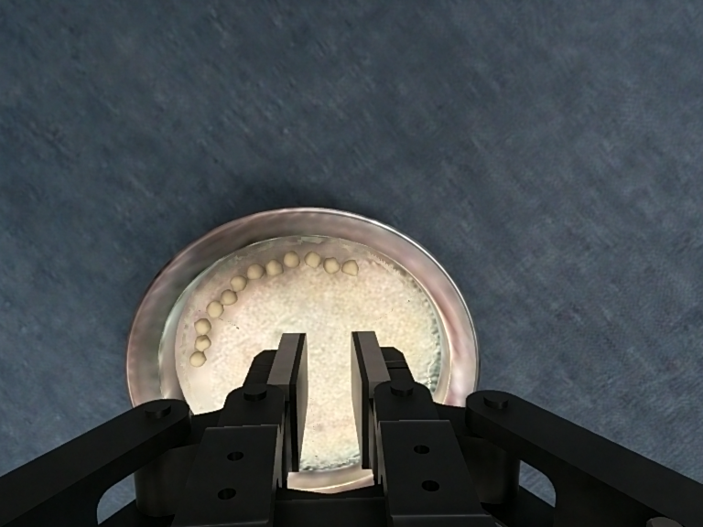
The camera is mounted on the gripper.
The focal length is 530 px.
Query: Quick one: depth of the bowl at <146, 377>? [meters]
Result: 0.206 meters.
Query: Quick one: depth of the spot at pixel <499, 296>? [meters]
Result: 0.246 meters.
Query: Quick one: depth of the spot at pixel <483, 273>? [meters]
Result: 0.242 meters.
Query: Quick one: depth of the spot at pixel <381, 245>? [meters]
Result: 0.196 meters.
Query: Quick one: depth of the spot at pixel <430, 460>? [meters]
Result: 0.080 meters.
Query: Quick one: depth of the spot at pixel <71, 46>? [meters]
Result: 0.207 meters.
